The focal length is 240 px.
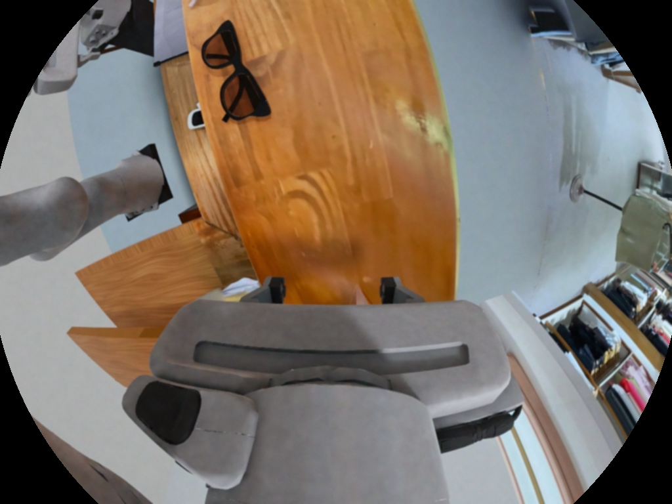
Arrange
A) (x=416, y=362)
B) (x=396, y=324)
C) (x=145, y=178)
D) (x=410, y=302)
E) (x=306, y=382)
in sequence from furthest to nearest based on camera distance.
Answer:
(x=145, y=178) → (x=410, y=302) → (x=396, y=324) → (x=416, y=362) → (x=306, y=382)

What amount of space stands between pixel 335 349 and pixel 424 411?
5.4 centimetres

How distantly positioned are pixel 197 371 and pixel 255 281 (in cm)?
61.2

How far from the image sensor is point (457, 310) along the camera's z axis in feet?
0.432

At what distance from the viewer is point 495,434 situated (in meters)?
0.069

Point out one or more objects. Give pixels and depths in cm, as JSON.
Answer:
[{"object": "black cat eye sunglasses", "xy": [242, 98], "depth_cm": 24.1}]

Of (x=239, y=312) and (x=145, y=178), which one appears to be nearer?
(x=239, y=312)

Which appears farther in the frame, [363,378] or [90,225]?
[90,225]

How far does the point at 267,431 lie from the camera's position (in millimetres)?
51

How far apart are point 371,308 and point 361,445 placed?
0.093 meters

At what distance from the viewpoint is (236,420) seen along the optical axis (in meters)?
0.054

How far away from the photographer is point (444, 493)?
0.128 ft

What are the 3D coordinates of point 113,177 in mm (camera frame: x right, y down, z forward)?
(-488, -164, 344)

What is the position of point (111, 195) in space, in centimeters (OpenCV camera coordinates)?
(-47.3, -11.9, 33.6)

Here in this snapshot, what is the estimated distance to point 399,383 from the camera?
90 millimetres

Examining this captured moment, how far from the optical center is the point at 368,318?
0.425 feet

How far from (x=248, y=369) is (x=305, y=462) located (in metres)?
0.066

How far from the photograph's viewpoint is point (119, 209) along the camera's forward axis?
1.234 feet
